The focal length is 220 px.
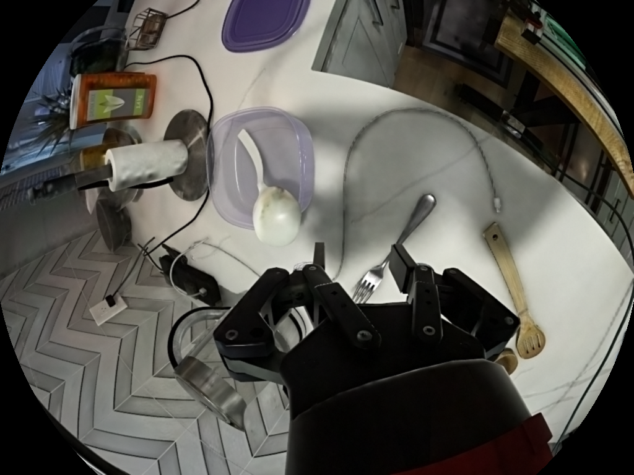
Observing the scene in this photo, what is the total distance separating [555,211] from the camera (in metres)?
0.17

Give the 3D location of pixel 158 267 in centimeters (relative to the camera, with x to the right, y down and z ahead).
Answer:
(-54.4, 10.3, 62.9)

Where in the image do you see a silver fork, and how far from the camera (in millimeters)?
[425, 204], 253 millimeters

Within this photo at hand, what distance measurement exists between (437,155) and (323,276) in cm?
21.7

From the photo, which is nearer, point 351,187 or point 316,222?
point 351,187

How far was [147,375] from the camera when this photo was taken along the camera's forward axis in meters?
0.35

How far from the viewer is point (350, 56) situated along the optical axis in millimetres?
358

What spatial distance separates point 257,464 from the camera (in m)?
0.28

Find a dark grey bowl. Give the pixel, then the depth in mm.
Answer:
[111, 221], 530 mm

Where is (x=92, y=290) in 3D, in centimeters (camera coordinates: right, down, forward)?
(-73.0, 17.2, 44.6)

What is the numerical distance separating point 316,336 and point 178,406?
0.53 m

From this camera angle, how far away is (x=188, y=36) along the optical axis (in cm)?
28.4

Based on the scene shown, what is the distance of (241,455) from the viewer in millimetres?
287

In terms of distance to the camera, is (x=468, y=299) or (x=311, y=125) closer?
(x=468, y=299)

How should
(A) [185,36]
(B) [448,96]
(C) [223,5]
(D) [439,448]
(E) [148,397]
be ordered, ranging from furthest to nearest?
(B) [448,96], (E) [148,397], (A) [185,36], (C) [223,5], (D) [439,448]

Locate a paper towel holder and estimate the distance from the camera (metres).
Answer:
[178, 169], 0.362 metres

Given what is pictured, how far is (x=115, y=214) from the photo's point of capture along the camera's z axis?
550 mm

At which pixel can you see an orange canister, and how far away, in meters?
(122,105), 0.310 meters

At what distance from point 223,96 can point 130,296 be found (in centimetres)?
63.5

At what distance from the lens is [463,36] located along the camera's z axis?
24.65 inches

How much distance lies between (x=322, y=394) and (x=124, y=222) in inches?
35.44

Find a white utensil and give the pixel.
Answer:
(280, 218)
